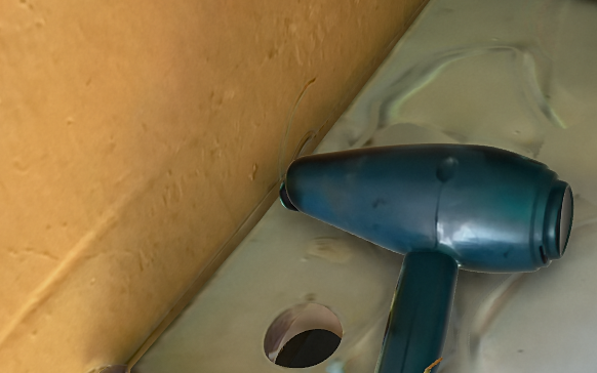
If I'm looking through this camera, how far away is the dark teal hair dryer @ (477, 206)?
54.7 cm
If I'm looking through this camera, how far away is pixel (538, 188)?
54.4 cm
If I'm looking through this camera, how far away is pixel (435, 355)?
53.1 cm
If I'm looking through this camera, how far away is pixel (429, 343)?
53.2 cm
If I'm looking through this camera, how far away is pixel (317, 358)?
78.3 cm
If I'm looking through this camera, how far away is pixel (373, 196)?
58.6 cm
